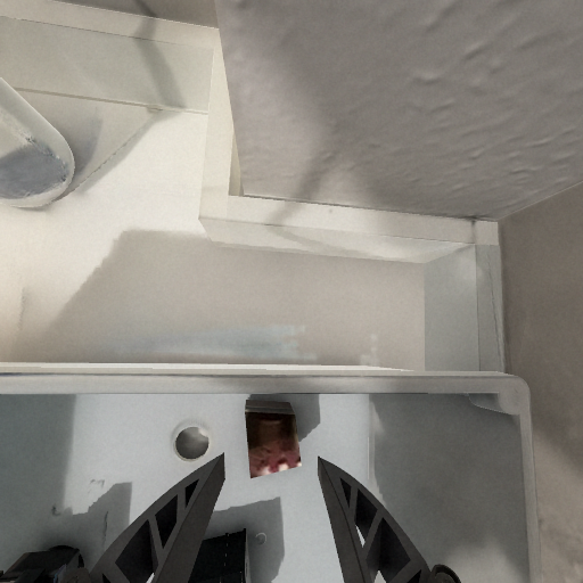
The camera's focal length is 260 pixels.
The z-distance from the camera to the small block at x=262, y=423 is 15.3 centimetres.
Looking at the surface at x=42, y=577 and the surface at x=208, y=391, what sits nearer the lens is the surface at x=208, y=391.
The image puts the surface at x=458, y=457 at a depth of 11.6 centimetres.
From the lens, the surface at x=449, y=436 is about 12.1 centimetres away.
